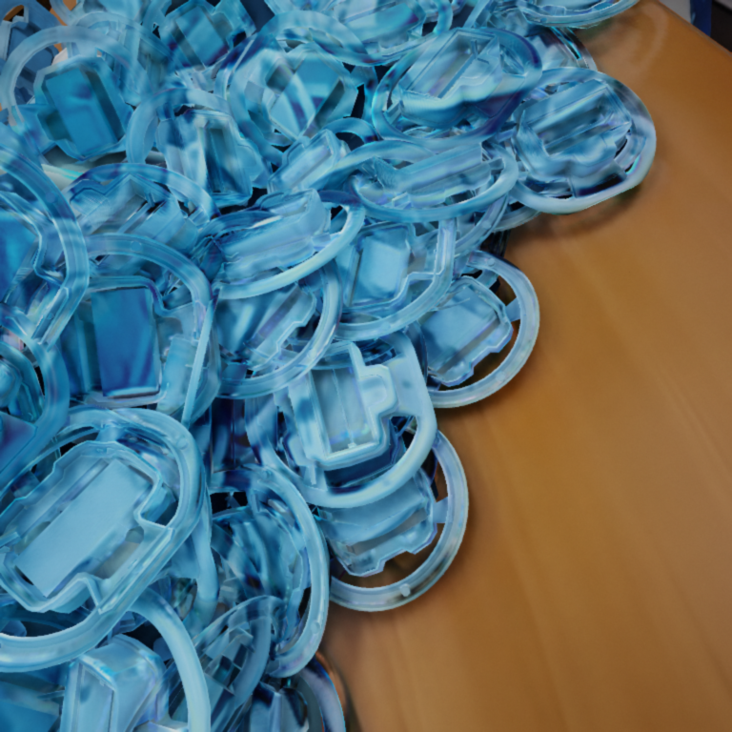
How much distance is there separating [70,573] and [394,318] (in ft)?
0.588

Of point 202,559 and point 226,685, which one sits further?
point 226,685

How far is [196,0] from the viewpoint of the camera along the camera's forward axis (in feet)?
1.429

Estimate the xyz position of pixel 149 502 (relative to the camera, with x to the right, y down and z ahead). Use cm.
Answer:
(-8.9, 5.6, 19.4)

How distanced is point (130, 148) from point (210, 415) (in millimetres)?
179

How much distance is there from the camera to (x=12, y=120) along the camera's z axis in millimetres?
331

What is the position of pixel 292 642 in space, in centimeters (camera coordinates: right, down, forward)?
(-3.8, 14.1, 24.0)

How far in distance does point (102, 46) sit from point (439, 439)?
352 mm

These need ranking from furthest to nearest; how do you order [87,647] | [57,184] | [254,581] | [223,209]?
[223,209] > [57,184] > [254,581] > [87,647]

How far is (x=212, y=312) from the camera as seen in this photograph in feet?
0.760

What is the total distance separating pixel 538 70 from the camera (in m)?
0.280

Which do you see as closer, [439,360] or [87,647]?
[87,647]

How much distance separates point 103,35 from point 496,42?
266 millimetres

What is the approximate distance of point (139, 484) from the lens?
203mm

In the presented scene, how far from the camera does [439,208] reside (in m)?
0.259

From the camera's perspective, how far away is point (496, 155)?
0.294m

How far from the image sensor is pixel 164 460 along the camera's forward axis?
211 mm
